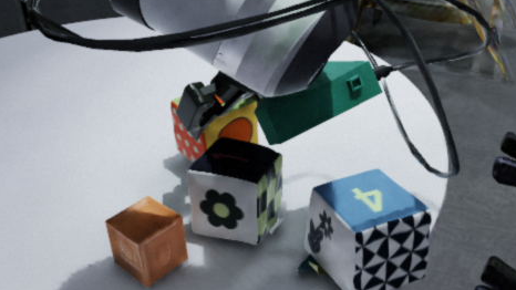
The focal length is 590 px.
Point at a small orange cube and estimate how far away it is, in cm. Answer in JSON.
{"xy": [133, 231], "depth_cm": 55.4}
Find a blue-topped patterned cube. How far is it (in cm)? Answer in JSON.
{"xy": [351, 226], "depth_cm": 48.5}
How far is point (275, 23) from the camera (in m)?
0.268
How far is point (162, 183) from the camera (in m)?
0.710
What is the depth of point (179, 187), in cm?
69.9
